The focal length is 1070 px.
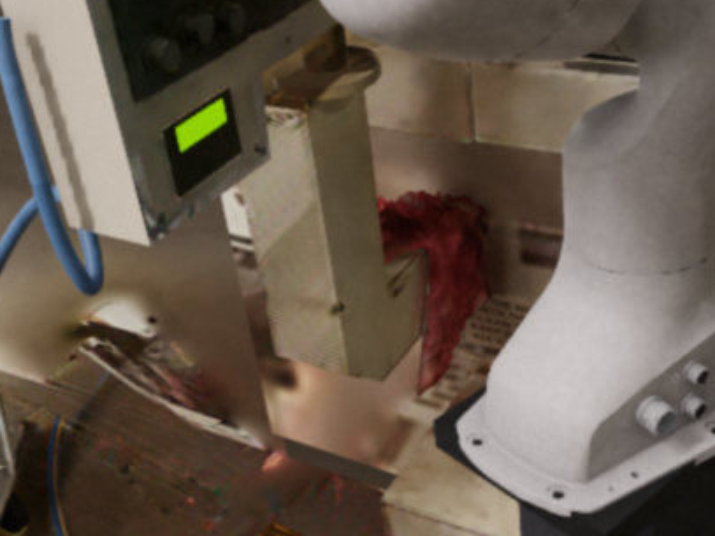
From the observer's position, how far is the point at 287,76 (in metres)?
1.018

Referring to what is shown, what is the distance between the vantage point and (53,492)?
6.162 ft

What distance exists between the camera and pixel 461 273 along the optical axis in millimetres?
1329

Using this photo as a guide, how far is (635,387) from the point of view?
2.401 ft

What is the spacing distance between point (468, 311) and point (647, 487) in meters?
0.631

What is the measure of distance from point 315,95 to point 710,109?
43.4cm

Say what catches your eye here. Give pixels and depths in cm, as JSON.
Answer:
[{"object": "red rag", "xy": [450, 227], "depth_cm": 129.3}, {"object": "blue air hose", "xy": [39, 176], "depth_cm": 69.4}]

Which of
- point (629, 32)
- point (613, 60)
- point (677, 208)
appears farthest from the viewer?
point (613, 60)

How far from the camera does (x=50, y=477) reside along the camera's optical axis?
1912 millimetres

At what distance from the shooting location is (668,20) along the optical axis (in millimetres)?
616

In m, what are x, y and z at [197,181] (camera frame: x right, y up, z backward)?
(-0.109, 0.059, -0.736)

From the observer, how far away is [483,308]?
4.723 ft

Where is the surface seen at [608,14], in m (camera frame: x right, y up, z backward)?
(0.125, 0.126, -0.530)

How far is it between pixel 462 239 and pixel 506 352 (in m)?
0.526

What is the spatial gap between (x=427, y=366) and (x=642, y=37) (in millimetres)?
726

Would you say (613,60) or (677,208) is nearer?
(677,208)

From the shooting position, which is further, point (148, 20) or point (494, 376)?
point (494, 376)

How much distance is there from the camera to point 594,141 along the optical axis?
2.303 feet
